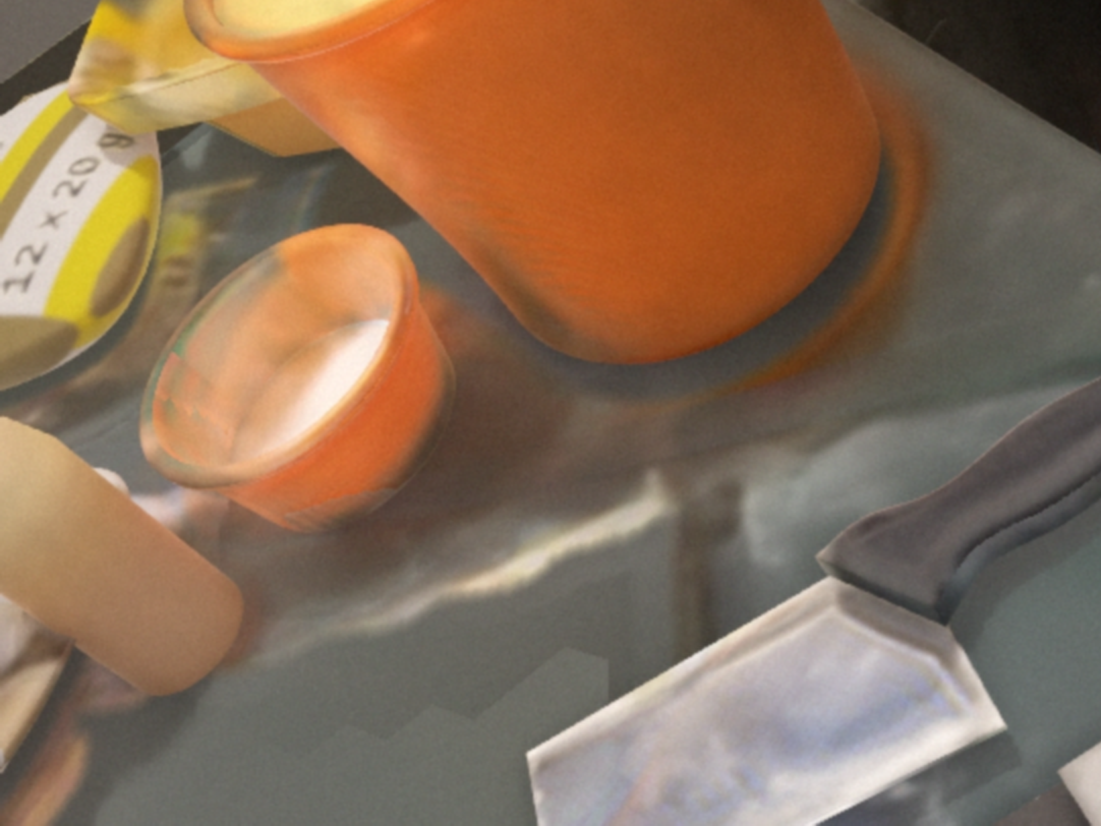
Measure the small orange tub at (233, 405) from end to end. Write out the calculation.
Physical size ~ 11.0 cm
Edges: (205, 490), (416, 279)
Apparent size = sqrt((416 - 205)**2 + (490 - 279)**2) = 298 px
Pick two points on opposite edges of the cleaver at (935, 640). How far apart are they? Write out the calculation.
Physical size ~ 7.7 cm
Edges: (861, 519), (994, 736)
Apparent size = sqrt((994 - 861)**2 + (736 - 519)**2) = 255 px
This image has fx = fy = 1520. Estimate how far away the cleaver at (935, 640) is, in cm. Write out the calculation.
Depth = focal length * physical size / apparent size = 1520 * 7.7 / 255 = 45.9 cm
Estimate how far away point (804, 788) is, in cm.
42.6
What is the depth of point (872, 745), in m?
0.42
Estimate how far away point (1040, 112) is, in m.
0.96
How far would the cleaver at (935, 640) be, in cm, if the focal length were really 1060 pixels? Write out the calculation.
Depth = focal length * physical size / apparent size = 1060 * 7.7 / 255 = 32.0 cm
